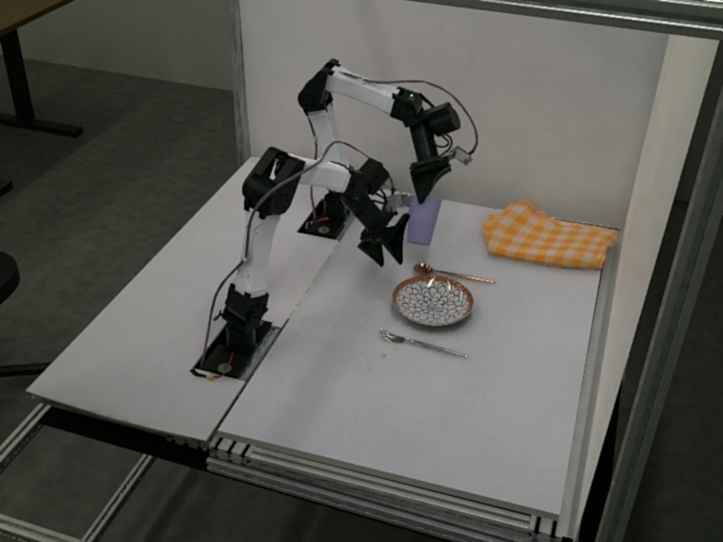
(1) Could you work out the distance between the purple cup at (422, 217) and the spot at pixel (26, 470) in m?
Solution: They're about 1.47 m apart.
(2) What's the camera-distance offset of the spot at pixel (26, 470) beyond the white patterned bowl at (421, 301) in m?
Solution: It's 0.52 m deeper.
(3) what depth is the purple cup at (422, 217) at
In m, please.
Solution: That's 2.18 m.
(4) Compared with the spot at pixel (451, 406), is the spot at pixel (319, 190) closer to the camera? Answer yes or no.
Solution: no
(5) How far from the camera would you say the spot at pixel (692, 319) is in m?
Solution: 3.36 m from the camera.
